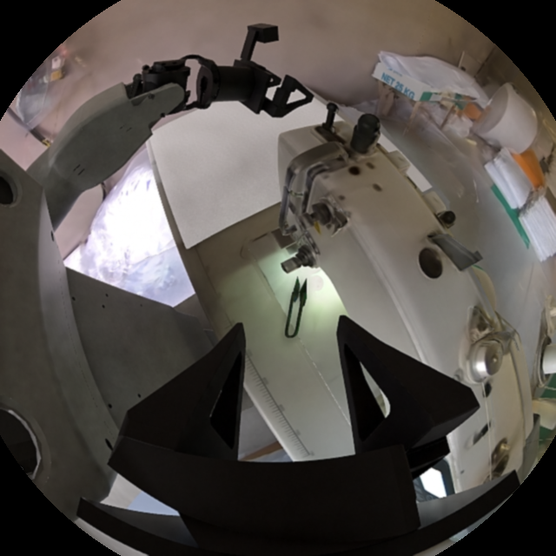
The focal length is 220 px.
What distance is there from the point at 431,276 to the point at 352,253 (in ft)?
0.188

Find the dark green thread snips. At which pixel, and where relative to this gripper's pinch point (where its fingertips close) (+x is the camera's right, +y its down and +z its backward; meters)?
(304, 290), offset (0.034, -0.007, -0.227)

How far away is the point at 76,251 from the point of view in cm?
106.3

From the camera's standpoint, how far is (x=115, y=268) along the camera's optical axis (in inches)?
42.98

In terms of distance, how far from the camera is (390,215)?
0.435 feet

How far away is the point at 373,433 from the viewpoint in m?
0.060

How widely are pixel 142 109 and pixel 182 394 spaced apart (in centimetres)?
26.9

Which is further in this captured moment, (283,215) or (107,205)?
(107,205)

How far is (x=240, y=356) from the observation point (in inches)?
4.03

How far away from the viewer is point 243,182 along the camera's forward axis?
1.295 feet

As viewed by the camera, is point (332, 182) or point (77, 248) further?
point (77, 248)

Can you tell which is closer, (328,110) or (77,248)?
(328,110)

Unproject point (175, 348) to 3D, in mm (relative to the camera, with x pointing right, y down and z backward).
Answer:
(-159, 109, -302)

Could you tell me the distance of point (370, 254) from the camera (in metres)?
0.126

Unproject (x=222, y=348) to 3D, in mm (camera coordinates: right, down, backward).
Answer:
(-22, 28, -81)

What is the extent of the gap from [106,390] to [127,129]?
263 mm

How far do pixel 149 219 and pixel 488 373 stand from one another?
1206 mm

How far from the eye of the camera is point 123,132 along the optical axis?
16.5 centimetres
